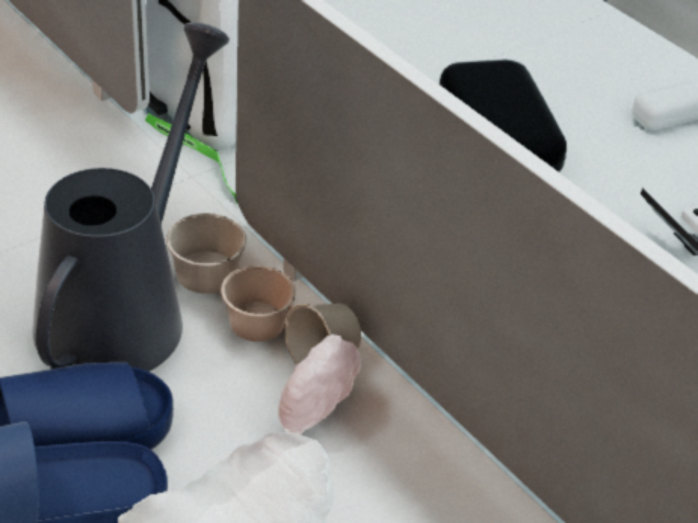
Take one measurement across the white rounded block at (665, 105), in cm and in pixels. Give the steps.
True size: about 5.0 cm
Opposite edges: (661, 87), (671, 125)
Size in the image = sqrt((671 - 661)^2 + (125 - 87)^2) = 39 px
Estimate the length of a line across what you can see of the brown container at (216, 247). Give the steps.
True size: about 8.9 cm
Opposite edges: (206, 213), (206, 292)
Size in the image = 292 - 213 = 79 px
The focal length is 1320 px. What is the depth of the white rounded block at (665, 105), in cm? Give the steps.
Distance from the camera = focal length * true size / size in the image = 1320 * 5.0 / 39 = 169.2 cm
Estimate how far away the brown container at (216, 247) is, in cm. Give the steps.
Distance from the camera = focal length * true size / size in the image = 1320 * 8.9 / 79 = 148.7 cm
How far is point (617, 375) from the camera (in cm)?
104.5
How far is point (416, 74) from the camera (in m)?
1.124
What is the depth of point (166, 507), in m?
1.029
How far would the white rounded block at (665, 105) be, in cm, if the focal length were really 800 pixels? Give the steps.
Distance from the camera = focal length * true size / size in the image = 800 * 5.0 / 39 = 102.6 cm
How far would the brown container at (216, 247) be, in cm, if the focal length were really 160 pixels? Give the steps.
Distance from the camera = focal length * true size / size in the image = 160 * 8.9 / 79 = 18.0 cm
